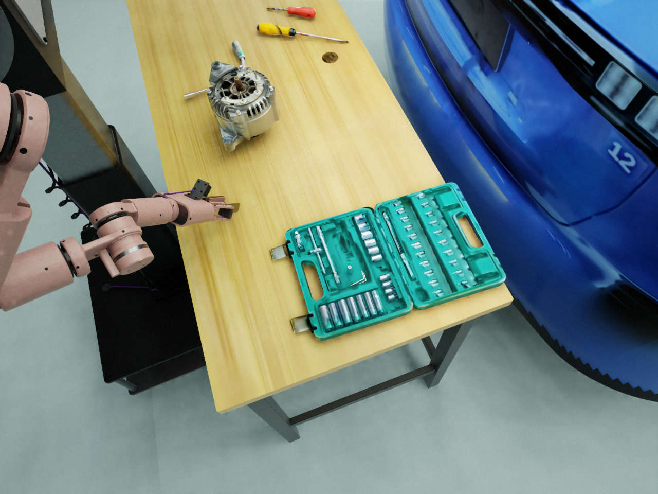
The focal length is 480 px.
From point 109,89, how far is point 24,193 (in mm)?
688

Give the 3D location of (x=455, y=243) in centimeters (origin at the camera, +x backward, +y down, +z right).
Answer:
(-98.6, -0.7, 26.1)

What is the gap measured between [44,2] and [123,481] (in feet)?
4.619

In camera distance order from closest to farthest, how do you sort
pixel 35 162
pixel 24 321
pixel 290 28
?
pixel 35 162 → pixel 290 28 → pixel 24 321

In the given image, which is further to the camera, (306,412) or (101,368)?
(101,368)

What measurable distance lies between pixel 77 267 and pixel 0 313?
1.545m

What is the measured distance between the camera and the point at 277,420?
123.8 cm

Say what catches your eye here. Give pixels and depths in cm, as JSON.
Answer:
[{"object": "silver alternator", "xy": [243, 90], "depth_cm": 107.3}, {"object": "yellow handled screwdriver", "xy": [290, 33], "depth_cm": 132.7}]

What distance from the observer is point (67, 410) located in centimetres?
168.5

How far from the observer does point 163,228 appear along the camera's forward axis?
49.61 inches

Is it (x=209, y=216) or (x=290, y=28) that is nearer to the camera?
(x=209, y=216)

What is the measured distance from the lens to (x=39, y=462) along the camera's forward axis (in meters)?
1.608

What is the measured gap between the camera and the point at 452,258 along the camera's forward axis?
962 millimetres

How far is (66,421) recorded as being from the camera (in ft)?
5.473

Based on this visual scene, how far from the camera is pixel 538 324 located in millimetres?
1282

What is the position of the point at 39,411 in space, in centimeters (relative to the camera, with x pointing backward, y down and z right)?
(-169.0, 58.2, -102.3)

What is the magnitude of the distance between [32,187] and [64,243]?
71.42 inches

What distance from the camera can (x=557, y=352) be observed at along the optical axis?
4.207ft
